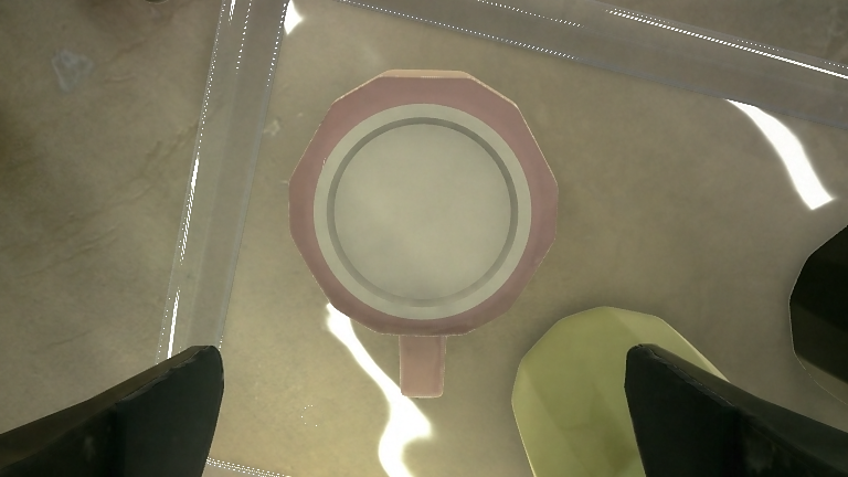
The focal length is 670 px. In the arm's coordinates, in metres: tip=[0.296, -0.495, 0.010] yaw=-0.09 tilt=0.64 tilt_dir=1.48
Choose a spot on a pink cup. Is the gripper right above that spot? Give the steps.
Pink cup: pixel (415, 172)
Where the gripper would land: (424, 298)
Offset right in the picture ≈ -0.002 m
Offset up in the picture ≈ 0.032 m
Picture right, in the arm's axes = (cos(yaw), sin(yaw)) = (cos(-0.09), sin(-0.09)) = (0.996, -0.090)
Picture up, in the arm's axes = (-sin(yaw), cos(yaw)) = (0.090, 0.996)
Move = offset right · picture right + offset up · picture up = -0.002 · (0.996, -0.090) + 0.032 · (0.090, 0.996) = (0.001, 0.032) m
Goal = tip + move = (0.296, -0.495) + (0.001, 0.032) = (0.297, -0.463) m
Length of the move = √(0.001² + 0.032²) = 0.032 m
Lined up (within 0.02 m)? 0.032 ≥ 0.02, so no
